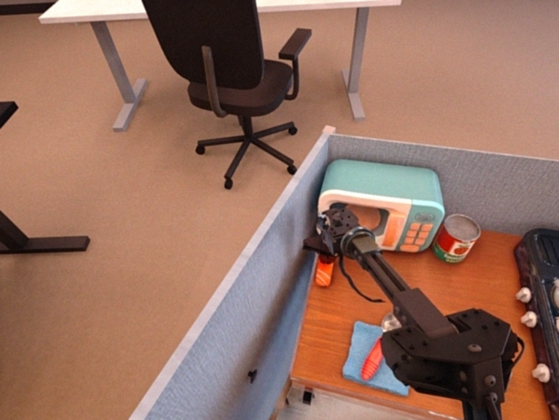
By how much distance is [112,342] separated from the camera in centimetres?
135.0

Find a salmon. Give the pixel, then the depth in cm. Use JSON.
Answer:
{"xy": [324, 273], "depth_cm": 66.7}

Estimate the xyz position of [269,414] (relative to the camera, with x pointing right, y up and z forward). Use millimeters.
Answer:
(-32, -674, 1123)

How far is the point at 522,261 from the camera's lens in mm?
671

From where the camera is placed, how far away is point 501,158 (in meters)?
0.620

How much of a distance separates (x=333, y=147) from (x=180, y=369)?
48.7 centimetres

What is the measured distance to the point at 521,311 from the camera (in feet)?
2.059

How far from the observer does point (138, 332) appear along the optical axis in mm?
1373

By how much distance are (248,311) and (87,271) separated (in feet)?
4.276

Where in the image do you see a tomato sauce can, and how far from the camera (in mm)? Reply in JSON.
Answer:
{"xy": [459, 250], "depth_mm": 663}

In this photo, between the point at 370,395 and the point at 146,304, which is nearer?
the point at 370,395

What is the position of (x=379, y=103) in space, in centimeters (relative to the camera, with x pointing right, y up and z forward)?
(69.7, 73.8, 236.1)

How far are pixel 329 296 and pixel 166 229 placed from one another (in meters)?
1.244

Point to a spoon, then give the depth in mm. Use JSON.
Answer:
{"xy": [371, 359], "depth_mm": 562}

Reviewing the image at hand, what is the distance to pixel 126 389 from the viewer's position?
123.6 cm

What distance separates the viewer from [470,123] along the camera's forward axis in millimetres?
2172

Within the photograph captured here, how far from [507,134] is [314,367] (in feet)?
7.021

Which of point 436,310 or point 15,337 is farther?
point 15,337

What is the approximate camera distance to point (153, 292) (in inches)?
58.46
